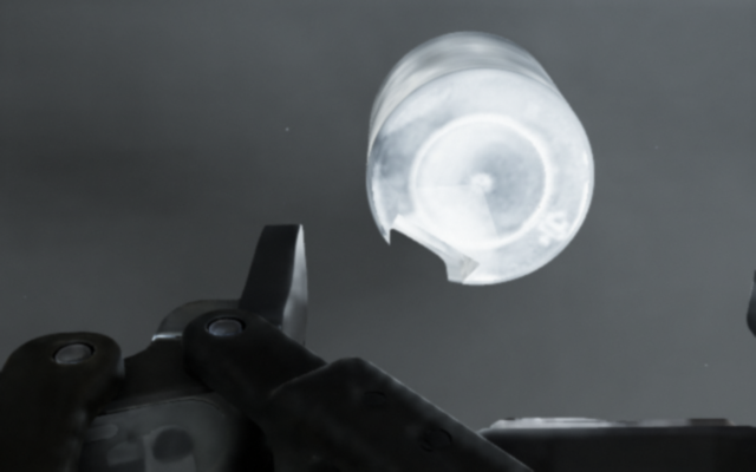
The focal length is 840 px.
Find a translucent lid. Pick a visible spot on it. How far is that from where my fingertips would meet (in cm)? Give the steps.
Where the fingertips would meet: pixel (516, 242), depth ~ 17.2 cm
Translucent lid: pixel (504, 168), depth ~ 21.1 cm
Ahead = object depth - fingertip depth = 21.1 - 17.2 = 3.9 cm
Right of the fingertips ~ 0.4 cm
Down from the fingertips ~ -1.8 cm
Straight-line distance = sqrt(ahead**2 + right**2 + down**2) = sqrt(3.9**2 + 0.4**2 + (-1.8)**2) = 4.3 cm
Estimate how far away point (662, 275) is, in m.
0.278
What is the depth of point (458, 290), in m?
0.281
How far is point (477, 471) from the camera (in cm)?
8.0
